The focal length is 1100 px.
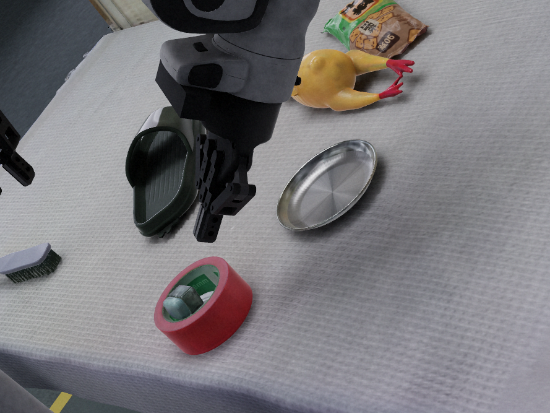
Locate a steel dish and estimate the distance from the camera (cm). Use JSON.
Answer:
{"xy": [356, 160], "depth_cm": 125.7}

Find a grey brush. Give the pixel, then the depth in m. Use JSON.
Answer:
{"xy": [16, 267], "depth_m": 1.563}

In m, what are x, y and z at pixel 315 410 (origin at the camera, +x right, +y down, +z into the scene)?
(0.037, 0.189, 1.018)

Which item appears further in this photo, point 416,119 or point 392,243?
point 416,119

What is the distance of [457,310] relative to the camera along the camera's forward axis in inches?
38.67

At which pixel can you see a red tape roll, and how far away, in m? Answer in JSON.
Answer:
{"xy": [223, 314], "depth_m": 1.161}

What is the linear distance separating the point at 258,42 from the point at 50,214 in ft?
2.549

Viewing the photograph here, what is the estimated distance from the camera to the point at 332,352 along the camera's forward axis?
3.445 feet

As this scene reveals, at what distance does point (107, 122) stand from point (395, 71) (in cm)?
66.6

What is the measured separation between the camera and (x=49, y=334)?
142.7cm

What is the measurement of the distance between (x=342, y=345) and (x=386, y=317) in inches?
2.03

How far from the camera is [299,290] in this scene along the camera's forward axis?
1.156m

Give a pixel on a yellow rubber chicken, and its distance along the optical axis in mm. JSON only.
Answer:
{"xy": [333, 91], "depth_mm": 1341}

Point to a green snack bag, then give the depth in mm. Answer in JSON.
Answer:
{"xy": [389, 37], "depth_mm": 1372}

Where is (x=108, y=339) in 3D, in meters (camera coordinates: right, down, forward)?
(-0.200, 0.160, 1.327)

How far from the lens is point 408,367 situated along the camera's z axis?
0.971m

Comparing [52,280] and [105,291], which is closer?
[105,291]

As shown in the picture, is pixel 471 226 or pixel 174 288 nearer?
pixel 471 226

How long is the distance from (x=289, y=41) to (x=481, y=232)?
0.256 metres

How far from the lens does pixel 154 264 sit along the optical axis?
1.389m

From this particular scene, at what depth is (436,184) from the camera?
1.134m

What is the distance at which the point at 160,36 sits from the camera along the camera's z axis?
194.7 cm
